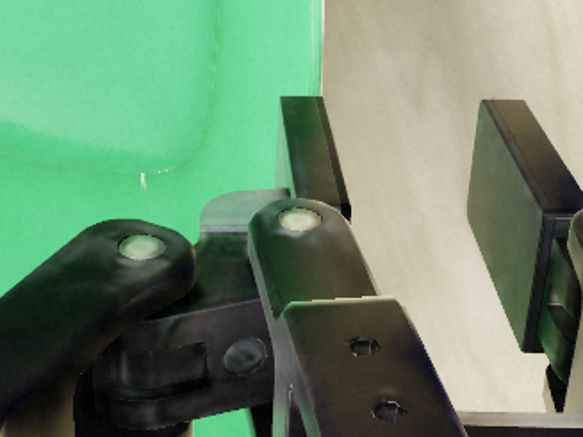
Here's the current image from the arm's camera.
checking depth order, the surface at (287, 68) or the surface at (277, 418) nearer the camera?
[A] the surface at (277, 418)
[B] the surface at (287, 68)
[A]

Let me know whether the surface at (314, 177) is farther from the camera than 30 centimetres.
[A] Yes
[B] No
[B]

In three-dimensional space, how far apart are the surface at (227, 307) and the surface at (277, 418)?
1.5 centimetres.

